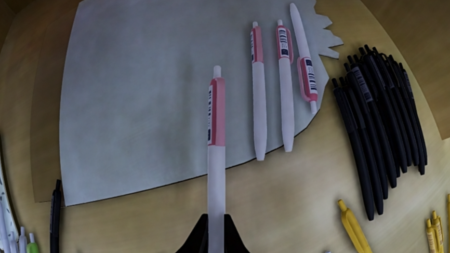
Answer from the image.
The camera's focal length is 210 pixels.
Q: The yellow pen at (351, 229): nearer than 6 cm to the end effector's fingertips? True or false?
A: False.
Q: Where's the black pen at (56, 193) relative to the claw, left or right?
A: Left, as far as I can tell.
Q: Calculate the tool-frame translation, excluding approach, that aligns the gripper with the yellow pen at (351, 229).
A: Move 11.3 cm right and 3.8 cm down.
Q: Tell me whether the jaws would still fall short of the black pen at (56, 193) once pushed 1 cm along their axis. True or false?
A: True.
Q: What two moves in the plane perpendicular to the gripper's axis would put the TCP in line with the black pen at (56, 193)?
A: It's 15.5 cm left and 2.0 cm down.
